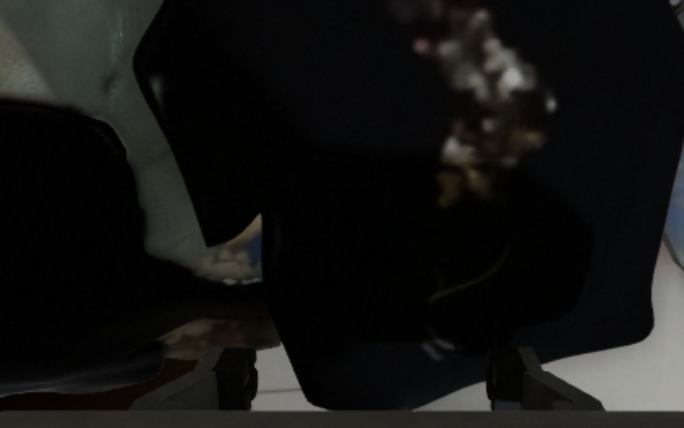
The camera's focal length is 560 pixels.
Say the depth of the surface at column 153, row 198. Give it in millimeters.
It's about 274mm away.
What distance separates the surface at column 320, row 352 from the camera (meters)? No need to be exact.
Roughly 0.20m.
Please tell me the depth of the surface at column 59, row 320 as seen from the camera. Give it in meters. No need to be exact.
Looks like 0.29m.
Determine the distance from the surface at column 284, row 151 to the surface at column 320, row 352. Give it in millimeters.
73mm or so.
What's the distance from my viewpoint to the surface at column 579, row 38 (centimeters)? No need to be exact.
It's roughly 15cm from the lens.
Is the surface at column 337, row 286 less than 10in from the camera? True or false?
True.
